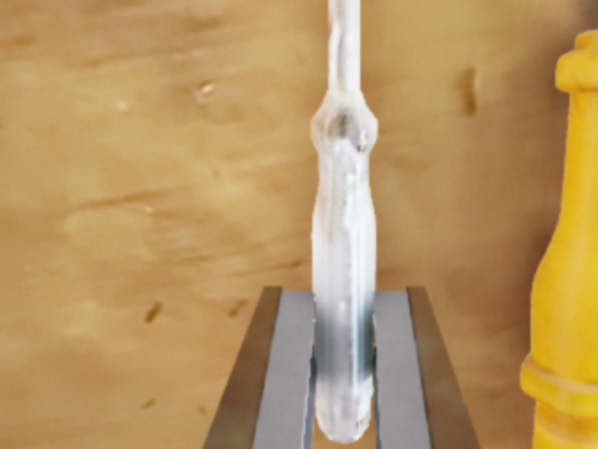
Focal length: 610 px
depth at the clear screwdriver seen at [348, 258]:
0.127 metres
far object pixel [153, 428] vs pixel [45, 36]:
Pixel [153, 428]
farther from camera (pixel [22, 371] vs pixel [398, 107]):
Pixel [22, 371]
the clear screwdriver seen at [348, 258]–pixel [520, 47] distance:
0.070 metres
